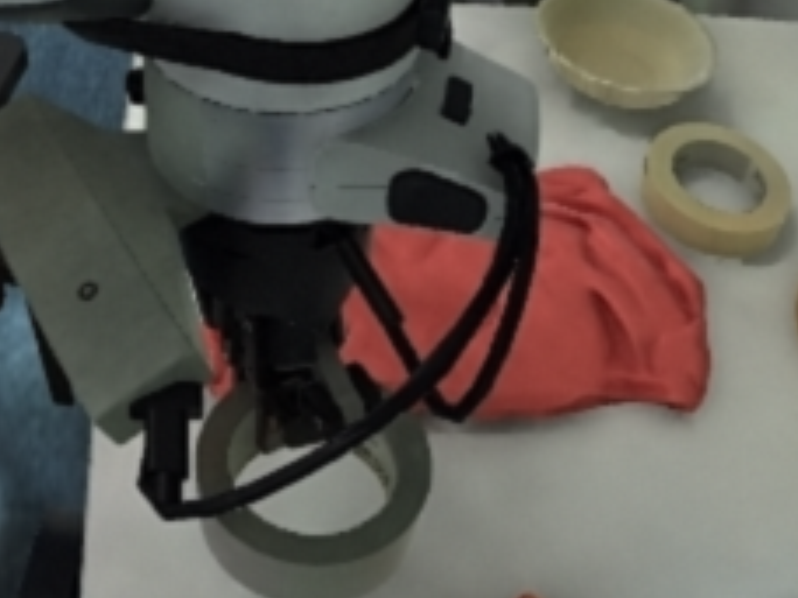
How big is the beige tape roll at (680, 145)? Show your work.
Actual size ~ 10.7 cm
Edges: (647, 157), (780, 223)
Size in the image = sqrt((780 - 647)**2 + (223 - 157)**2) = 148 px
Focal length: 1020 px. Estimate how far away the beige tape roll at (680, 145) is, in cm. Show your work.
Depth = focal length * actual size / size in the image = 1020 * 10.7 / 148 = 73.7 cm
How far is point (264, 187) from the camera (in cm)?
30.6
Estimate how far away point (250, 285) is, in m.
0.350
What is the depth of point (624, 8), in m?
0.858
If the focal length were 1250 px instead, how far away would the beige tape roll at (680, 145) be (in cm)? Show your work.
Depth = focal length * actual size / size in the image = 1250 * 10.7 / 148 = 90.4 cm
